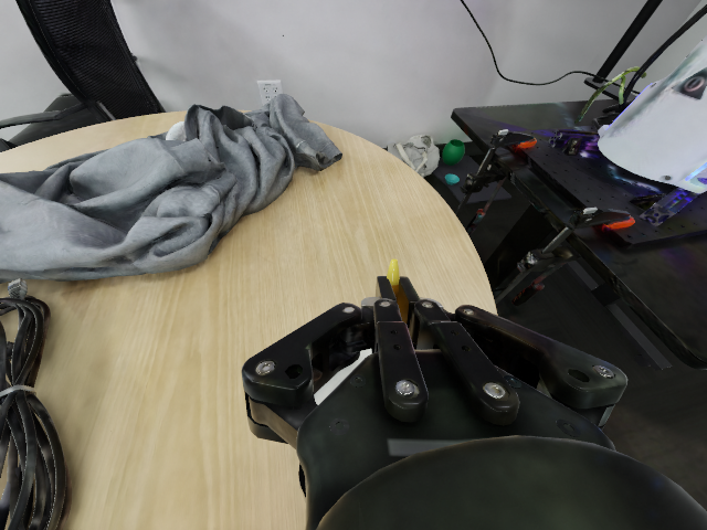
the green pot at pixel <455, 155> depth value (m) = 1.73
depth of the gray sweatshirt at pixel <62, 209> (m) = 0.30
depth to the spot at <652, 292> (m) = 0.31
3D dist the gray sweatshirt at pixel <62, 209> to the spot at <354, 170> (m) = 0.42
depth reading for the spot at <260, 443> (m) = 0.24
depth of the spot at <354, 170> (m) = 0.50
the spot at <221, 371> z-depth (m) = 0.27
